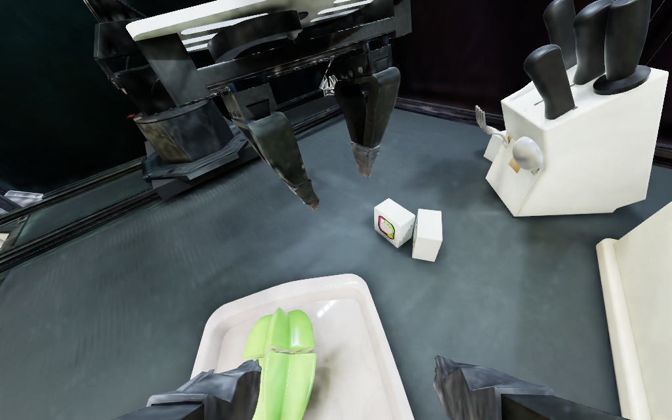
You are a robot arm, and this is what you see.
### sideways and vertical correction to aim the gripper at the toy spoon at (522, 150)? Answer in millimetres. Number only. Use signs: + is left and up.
[-151, +112]

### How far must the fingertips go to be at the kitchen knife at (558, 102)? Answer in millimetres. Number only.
227

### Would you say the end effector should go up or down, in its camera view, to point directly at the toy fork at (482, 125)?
up

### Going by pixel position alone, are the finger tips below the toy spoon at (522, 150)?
Yep

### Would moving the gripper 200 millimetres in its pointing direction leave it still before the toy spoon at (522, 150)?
Nope

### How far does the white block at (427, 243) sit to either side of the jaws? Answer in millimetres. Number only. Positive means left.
-81

